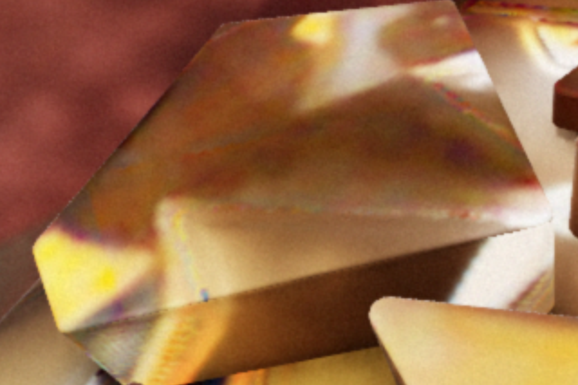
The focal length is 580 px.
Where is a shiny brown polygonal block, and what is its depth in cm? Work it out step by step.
Position in the image: (356, 158)
Opposite edges: (41, 235), (520, 142)
Size in the image = √((520 - 41)² + (235 - 142)²) = 488 px
Physical size ≈ 6.9 cm
Depth = focal length × physical size / size in the image = 580 × 6.9 / 488 = 8.2 cm
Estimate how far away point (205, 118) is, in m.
0.10
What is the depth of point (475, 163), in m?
0.07
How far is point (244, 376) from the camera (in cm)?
8.5
